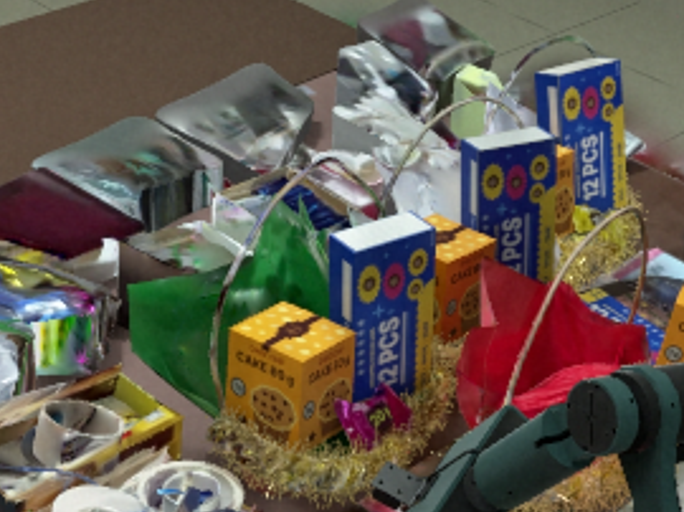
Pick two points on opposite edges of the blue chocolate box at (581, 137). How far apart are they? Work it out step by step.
Physical size ≈ 17.6 cm
Edges: (577, 61), (585, 207)
Apparent size = √((585 - 577)² + (207 - 61)²) = 146 px
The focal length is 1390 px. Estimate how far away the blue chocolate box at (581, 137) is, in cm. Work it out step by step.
Distance from the camera = focal length · physical size / apparent size = 1390 · 17.6 / 146 = 167.6 cm
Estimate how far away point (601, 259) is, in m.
1.665
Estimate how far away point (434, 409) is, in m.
1.389
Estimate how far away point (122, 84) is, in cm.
198.0
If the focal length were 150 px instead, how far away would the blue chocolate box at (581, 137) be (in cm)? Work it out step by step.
Distance from the camera = focal length · physical size / apparent size = 150 · 17.6 / 146 = 18.1 cm
